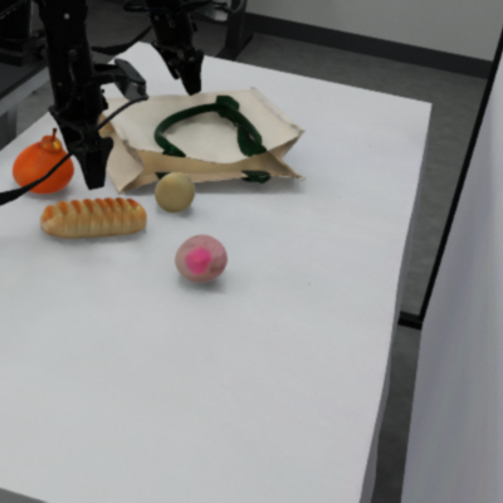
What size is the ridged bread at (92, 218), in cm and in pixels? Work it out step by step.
Physical size ≈ 15.0 cm
Opposite edges: (39, 222), (147, 214)
Size in pixels = √((147 - 39)² + (222 - 214)²) = 108 px
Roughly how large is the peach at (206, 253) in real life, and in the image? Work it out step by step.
Physical size ≈ 6.5 cm
Opposite edges: (183, 277), (219, 241)
Size in pixels = √((219 - 183)² + (277 - 241)²) = 51 px
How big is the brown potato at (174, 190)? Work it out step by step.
Physical size ≈ 5.9 cm
Opposite edges: (174, 172), (174, 212)
Size in pixels = 212 - 172 = 40 px
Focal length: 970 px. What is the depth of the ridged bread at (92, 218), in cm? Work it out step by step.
Distance = focal length · physical size / size in pixels = 970 · 15.0 / 108 = 134.7 cm
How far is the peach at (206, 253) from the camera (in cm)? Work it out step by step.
Distance = focal length · physical size / size in pixels = 970 · 6.5 / 51 = 123.6 cm
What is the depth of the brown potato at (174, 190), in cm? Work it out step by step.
Distance = focal length · physical size / size in pixels = 970 · 5.9 / 40 = 143.1 cm
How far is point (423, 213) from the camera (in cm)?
332.0
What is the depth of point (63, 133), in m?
1.34
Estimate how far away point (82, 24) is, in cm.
118.3
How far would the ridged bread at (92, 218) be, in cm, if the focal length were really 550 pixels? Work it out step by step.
Distance = focal length · physical size / size in pixels = 550 · 15.0 / 108 = 76.4 cm
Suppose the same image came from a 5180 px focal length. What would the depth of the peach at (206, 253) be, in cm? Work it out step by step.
Distance = focal length · physical size / size in pixels = 5180 · 6.5 / 51 = 660.2 cm
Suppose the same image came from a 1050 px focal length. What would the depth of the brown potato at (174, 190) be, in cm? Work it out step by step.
Distance = focal length · physical size / size in pixels = 1050 · 5.9 / 40 = 154.9 cm
